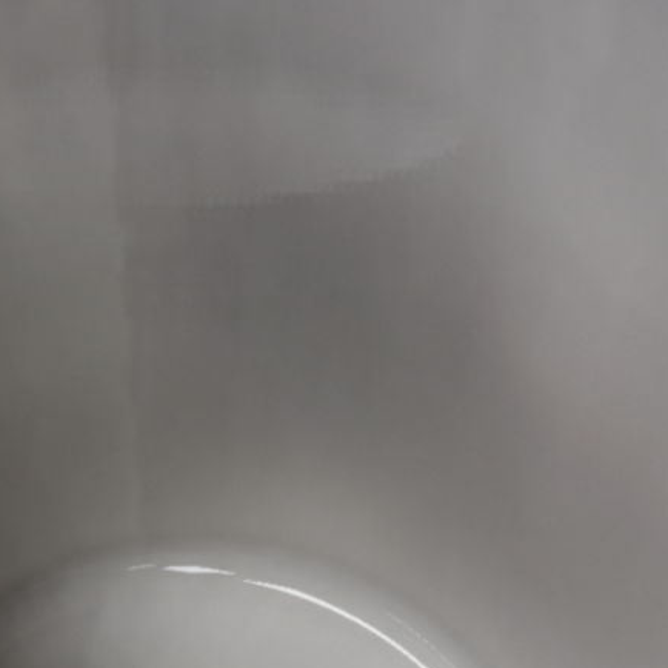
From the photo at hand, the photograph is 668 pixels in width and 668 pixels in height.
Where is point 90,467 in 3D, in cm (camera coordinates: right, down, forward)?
(-2.0, 1.1, 15.6)

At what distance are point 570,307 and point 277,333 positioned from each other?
1.05 inches

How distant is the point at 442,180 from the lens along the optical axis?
12.5 cm

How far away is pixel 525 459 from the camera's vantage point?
0.460ft

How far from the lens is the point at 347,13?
116 mm

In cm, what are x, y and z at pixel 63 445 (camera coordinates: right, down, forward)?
(-2.2, 0.9, 15.2)

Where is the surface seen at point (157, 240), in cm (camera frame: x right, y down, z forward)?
(-1.3, -0.7, 13.5)

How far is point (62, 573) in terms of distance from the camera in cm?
16.7

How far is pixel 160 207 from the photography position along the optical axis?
132 mm

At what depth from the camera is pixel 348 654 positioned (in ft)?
0.546

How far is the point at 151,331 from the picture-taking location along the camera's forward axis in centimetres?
14.3

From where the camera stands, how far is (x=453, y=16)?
11.3 cm

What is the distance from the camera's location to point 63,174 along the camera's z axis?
12.7 centimetres
